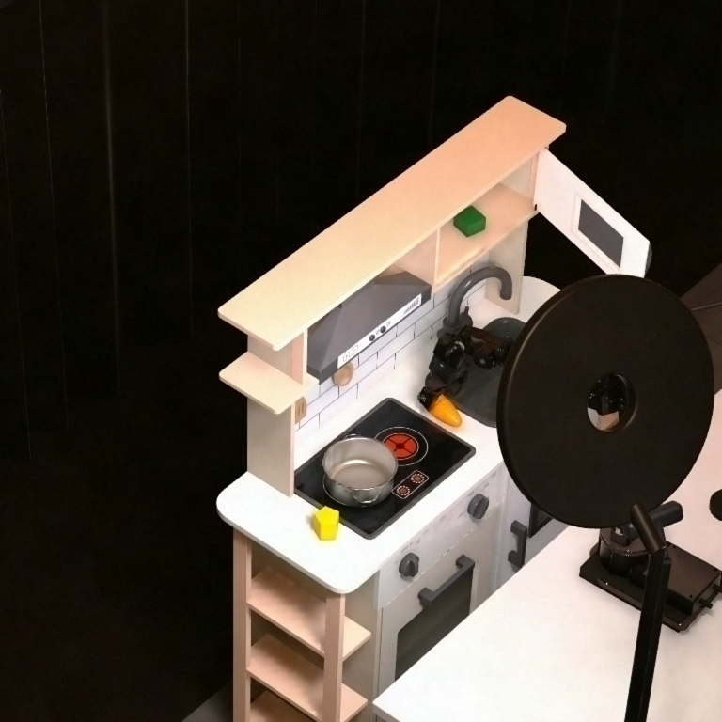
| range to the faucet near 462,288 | 4.57m. |
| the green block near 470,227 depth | 4.44m. |
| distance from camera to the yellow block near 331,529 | 4.29m. |
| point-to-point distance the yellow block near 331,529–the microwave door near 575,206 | 0.66m. |
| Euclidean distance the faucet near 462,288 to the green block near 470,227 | 0.17m. |
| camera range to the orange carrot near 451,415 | 4.48m. |
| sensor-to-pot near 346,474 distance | 4.41m. |
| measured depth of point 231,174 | 5.30m. |
